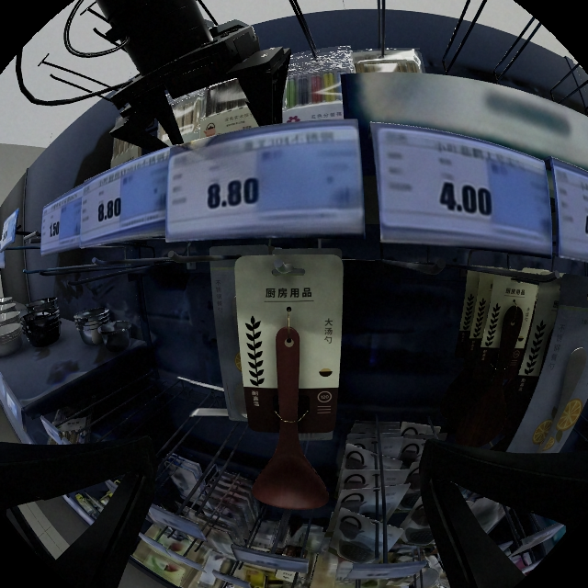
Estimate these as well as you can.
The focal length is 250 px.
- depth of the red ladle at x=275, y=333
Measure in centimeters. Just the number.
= 16.8
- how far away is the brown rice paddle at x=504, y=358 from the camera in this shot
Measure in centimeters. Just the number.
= 22.5
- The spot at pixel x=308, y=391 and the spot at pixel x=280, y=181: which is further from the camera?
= spot at pixel x=308, y=391
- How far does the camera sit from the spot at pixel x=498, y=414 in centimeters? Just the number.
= 23.8
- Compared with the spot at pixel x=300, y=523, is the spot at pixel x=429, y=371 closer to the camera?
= Yes
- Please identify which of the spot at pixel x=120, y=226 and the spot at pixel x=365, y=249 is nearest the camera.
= spot at pixel x=120, y=226
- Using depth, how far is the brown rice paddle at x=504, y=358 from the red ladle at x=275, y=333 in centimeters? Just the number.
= 28.0
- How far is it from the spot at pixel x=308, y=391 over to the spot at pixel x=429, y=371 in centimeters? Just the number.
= 39.0
